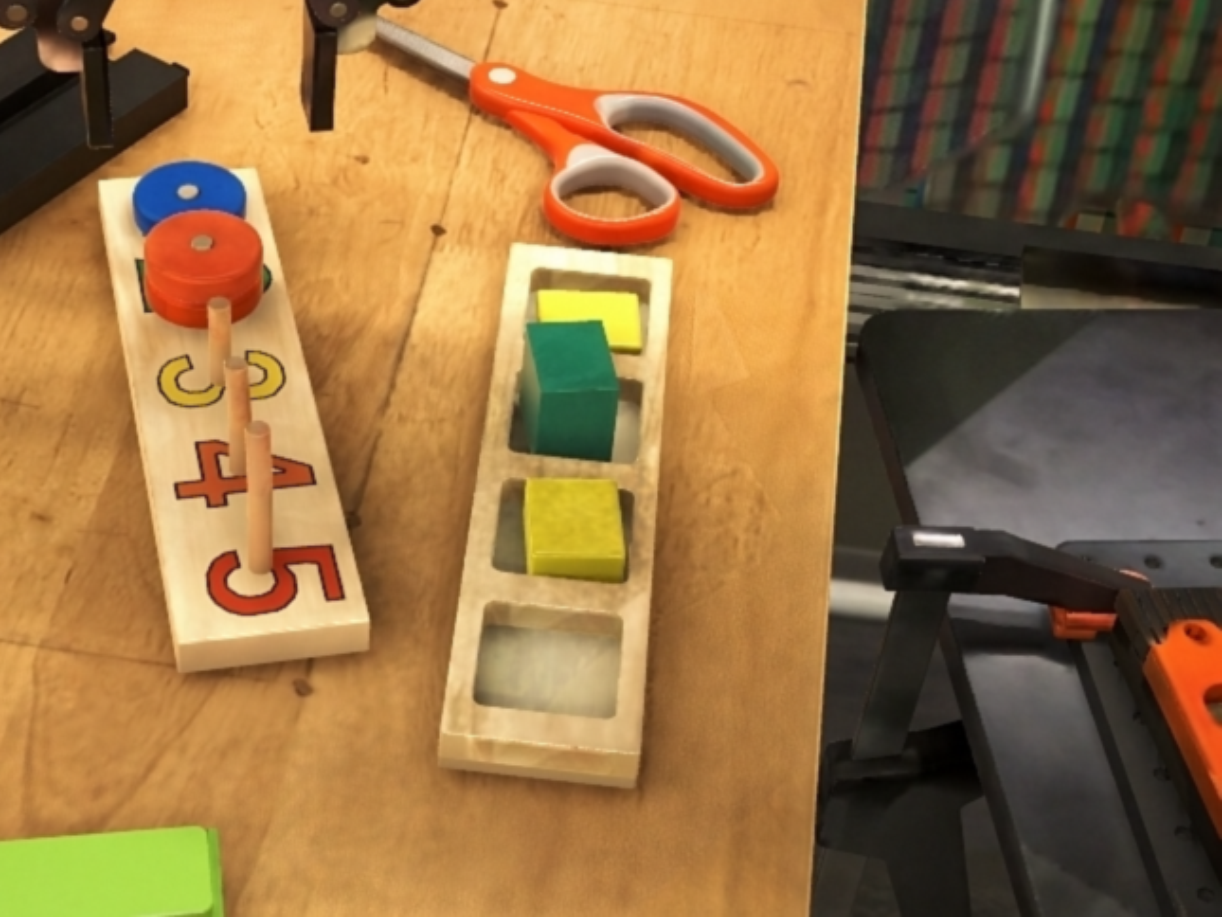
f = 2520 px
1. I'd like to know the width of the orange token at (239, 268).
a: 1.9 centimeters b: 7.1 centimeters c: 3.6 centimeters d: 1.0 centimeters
c: 3.6 centimeters
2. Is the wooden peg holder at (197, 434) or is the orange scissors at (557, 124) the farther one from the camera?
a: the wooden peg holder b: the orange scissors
b: the orange scissors
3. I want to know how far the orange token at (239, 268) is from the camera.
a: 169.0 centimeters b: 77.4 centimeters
b: 77.4 centimeters
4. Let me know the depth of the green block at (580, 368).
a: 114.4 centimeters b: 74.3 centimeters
b: 74.3 centimeters
